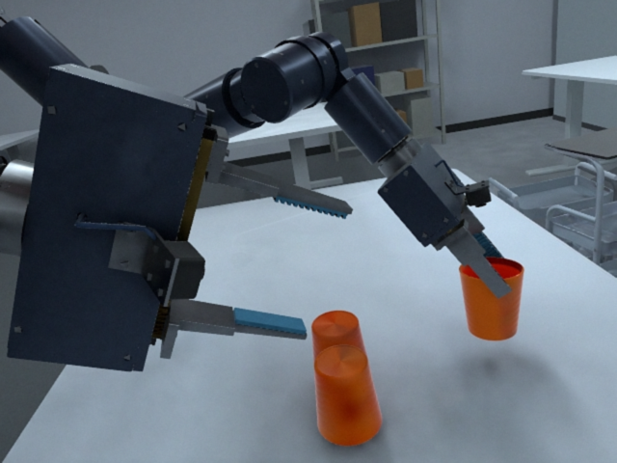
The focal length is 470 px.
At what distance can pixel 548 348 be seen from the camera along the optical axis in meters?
0.557

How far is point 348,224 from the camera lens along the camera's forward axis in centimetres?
101.8

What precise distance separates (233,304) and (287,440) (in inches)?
12.37

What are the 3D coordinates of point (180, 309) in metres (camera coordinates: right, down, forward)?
(-0.080, 0.049, 0.297)

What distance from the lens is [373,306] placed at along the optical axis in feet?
2.299

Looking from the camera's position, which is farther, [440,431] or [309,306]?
[309,306]

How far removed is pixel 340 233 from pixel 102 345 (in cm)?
72.9

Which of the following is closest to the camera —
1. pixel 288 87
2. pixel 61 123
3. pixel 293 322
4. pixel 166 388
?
pixel 61 123

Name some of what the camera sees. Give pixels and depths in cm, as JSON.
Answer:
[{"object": "orange cup", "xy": [338, 418], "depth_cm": 46.1}]

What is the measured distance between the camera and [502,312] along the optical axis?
0.513m

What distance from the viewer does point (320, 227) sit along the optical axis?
3.368ft

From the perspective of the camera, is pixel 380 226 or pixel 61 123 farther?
pixel 380 226

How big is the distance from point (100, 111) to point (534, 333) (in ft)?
1.824

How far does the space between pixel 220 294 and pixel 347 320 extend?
13.18 inches

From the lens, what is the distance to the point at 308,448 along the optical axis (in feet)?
1.559

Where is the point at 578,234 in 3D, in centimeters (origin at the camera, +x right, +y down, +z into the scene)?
(90.2, 1.1, 157.5)

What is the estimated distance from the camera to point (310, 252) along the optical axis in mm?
913

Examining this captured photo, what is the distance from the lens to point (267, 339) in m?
0.664
